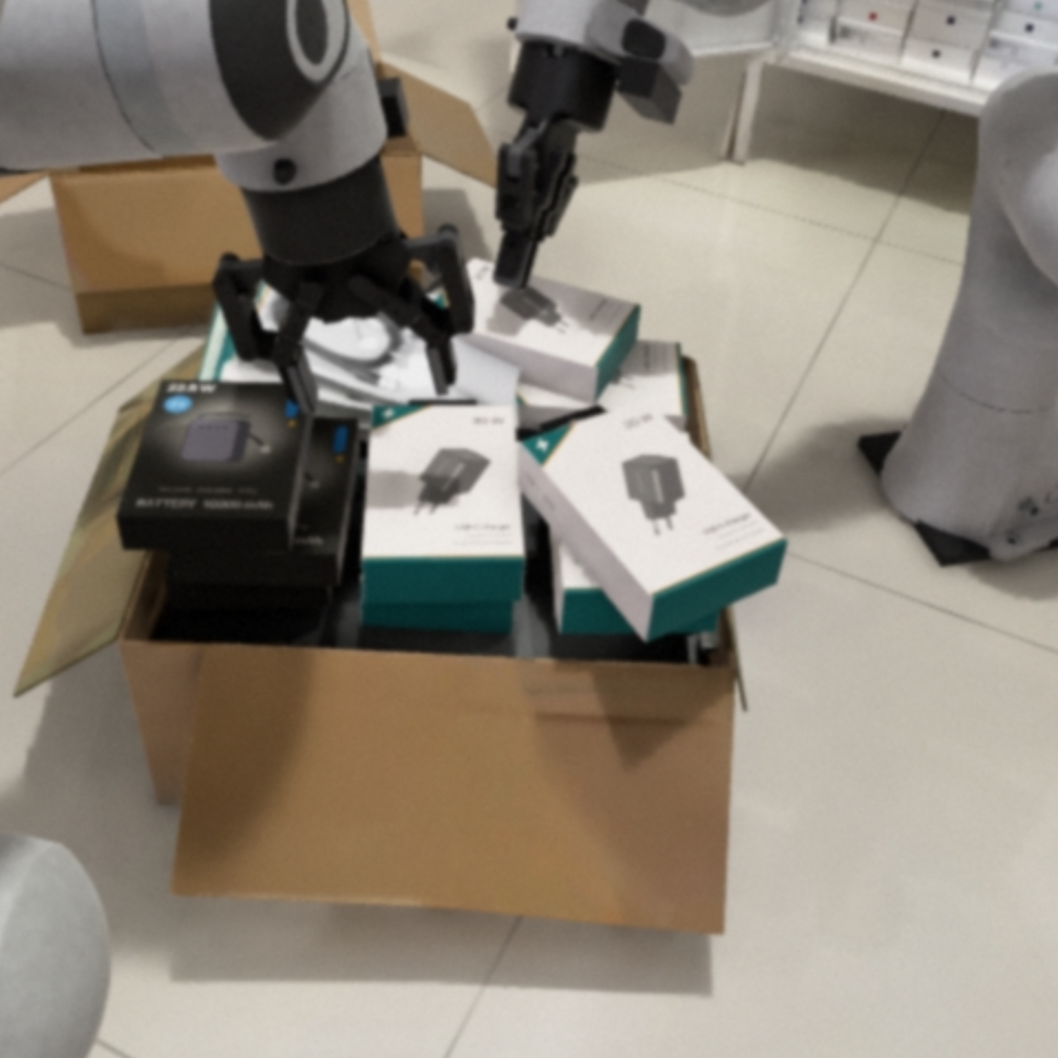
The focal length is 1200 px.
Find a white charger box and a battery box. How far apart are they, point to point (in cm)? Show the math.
White charger box: pixel (440, 473), depth ≈ 78.4 cm
Battery box: pixel (184, 500), depth ≈ 70.9 cm
Offset in the image plane ≈ 14.3 cm
Depth offset = 78.4 - 70.9 = 7.5 cm
Straight-line distance = √(offset in the image plane² + depth offset²) = √(14.3² + 7.5²) = 16.1 cm
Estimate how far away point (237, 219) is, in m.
1.190
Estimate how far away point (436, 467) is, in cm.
78.9
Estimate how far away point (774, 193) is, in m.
1.607
